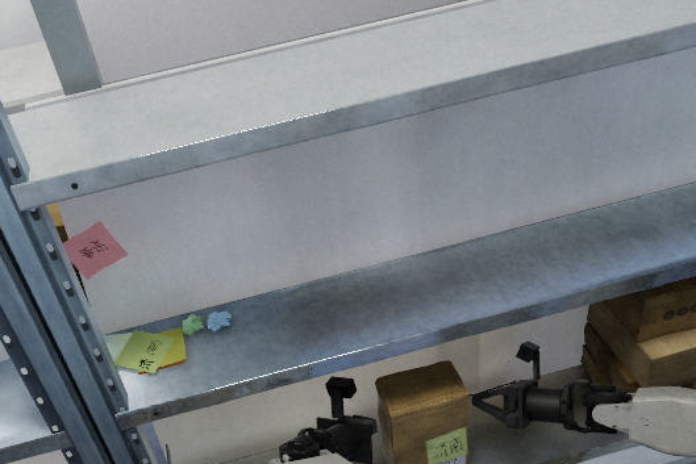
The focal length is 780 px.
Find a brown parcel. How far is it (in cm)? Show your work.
Position in the image: (421, 410)
Edges: (381, 436), (469, 414)
Size in pixels = sqrt((469 - 381)^2 + (436 - 414)^2) = 91 px
True size ≈ 16.2 cm
Distance from the camera = focal length * true size / size in pixels = 780 * 16.2 / 91 = 138.9 cm
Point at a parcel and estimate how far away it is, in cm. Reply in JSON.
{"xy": [672, 355], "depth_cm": 132.1}
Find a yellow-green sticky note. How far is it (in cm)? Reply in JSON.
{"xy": [146, 358], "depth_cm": 119.1}
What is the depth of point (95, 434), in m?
1.16
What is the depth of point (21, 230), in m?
0.91
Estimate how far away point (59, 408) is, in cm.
108.5
